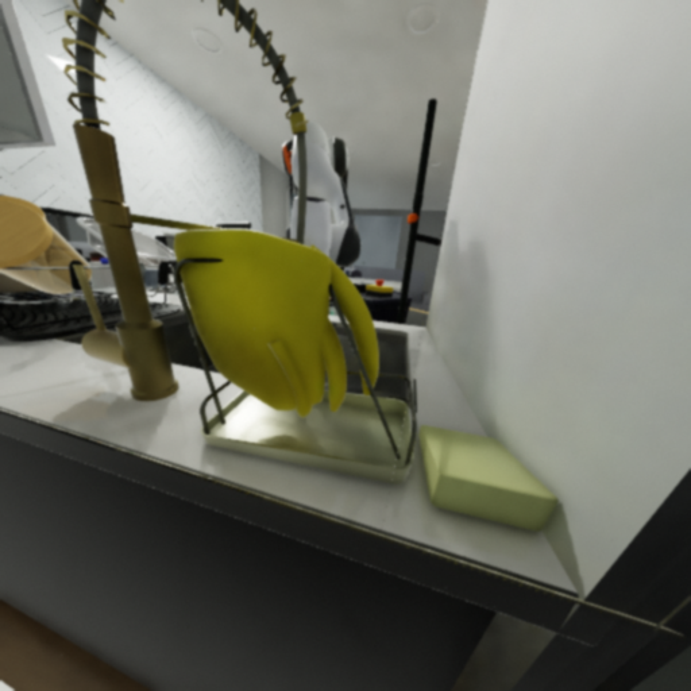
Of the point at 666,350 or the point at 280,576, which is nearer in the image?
the point at 666,350

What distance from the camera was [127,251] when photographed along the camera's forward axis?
22.5 cm

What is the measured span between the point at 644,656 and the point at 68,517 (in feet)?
2.117

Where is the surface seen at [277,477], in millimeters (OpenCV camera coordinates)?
(-57, 111, 188)

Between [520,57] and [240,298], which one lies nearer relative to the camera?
[240,298]

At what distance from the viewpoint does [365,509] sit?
0.169 meters

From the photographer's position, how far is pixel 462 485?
0.161 meters

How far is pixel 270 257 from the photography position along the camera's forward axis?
0.156m

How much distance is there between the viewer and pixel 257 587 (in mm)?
264

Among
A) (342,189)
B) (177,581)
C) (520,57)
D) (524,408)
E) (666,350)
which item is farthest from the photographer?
(342,189)

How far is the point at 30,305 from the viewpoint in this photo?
0.589 metres

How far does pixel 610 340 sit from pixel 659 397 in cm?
3.8

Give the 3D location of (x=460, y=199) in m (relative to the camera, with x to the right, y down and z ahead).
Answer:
(0.245, -0.311, 0.475)

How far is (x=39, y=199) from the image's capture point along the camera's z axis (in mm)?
1178

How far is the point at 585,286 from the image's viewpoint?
5.99 inches

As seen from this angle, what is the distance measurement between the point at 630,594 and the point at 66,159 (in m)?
2.359

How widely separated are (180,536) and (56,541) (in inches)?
14.12

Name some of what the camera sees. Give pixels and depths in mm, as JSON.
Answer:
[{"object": "sponge caddy", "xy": [317, 440], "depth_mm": 225}, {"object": "green sponge", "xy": [481, 463], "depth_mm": 182}, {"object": "gold faucet", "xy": [132, 340], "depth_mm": 244}, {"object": "yellow rubber dish glove", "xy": [293, 334], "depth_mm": 178}]
